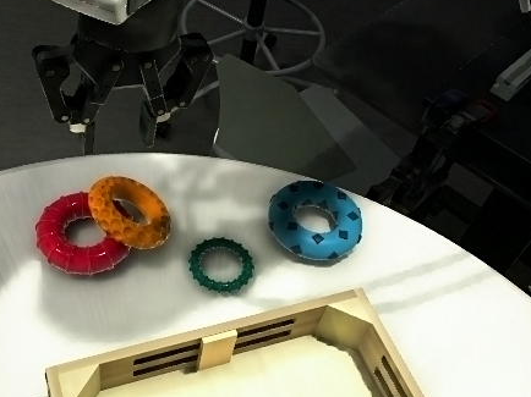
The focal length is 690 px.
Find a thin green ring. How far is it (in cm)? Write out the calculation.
Location: (193, 266)
Edges: (189, 265), (254, 265)
Span in the image = 254 - 189 = 65 px
Actual span ~ 6.3 cm
Distance = focal length * actual span / span in the image = 690 * 6.3 / 65 = 66.9 cm
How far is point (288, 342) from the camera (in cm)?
62.1
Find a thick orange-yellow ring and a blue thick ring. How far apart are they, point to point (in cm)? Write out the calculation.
Thick orange-yellow ring: pixel (97, 194), depth ~ 64.8 cm
Blue thick ring: pixel (332, 203), depth ~ 70.9 cm
Difference across the image ~ 23.4 cm
Depth difference = 70.9 - 64.8 = 6.1 cm
Distance = sqrt(difference across the image**2 + depth difference**2) = sqrt(23.4**2 + 6.1**2) = 24.2 cm
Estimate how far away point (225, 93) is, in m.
1.71
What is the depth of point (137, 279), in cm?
65.5
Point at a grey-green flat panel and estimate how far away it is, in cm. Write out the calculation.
Location: (275, 132)
Edges: (220, 99), (356, 169)
Span in the image = sqrt((356 - 220)**2 + (169 - 99)**2) = 153 px
Actual span ~ 37.3 cm
Distance = focal length * actual span / span in the image = 690 * 37.3 / 153 = 168.2 cm
